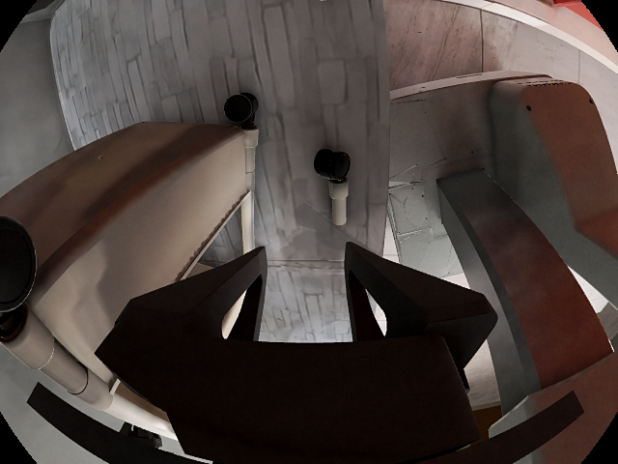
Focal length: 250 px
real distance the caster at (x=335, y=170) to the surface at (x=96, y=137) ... 0.388m.
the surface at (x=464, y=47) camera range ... 0.449m.
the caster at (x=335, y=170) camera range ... 0.224m.
